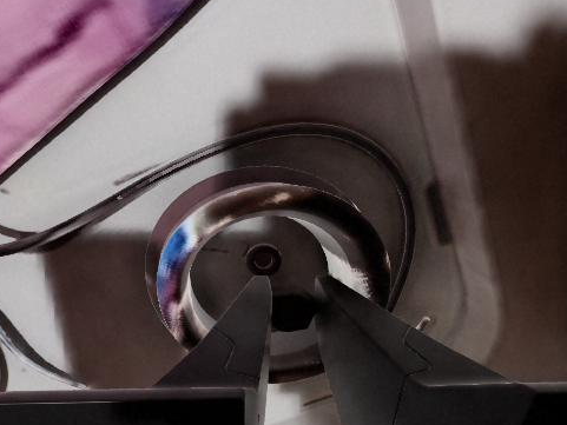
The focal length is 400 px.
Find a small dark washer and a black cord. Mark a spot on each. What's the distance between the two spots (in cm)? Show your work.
Small dark washer: at (270, 248), depth ≈ 12.9 cm
Black cord: at (305, 130), depth ≈ 11.1 cm
Gap across the image ≈ 3.3 cm
Depth gap = 12.9 - 11.1 = 1.8 cm
Straight-line distance = √(gap across the image² + depth gap²) = √(3.3² + 1.8²) = 3.8 cm
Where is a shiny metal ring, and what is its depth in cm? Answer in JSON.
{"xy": [290, 196], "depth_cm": 9.6}
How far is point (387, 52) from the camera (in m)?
0.11
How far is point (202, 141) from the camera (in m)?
0.12
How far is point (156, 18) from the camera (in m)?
0.09
